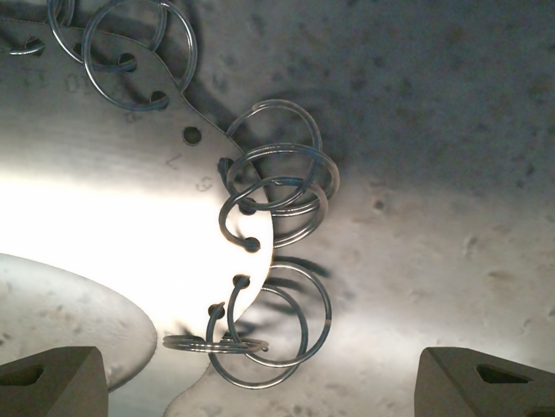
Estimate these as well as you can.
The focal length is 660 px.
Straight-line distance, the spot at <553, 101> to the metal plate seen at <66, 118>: 100 mm.
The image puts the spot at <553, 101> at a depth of 134 mm.
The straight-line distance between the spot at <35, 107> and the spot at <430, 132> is 82 mm.
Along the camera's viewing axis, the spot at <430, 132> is 138 mm out.
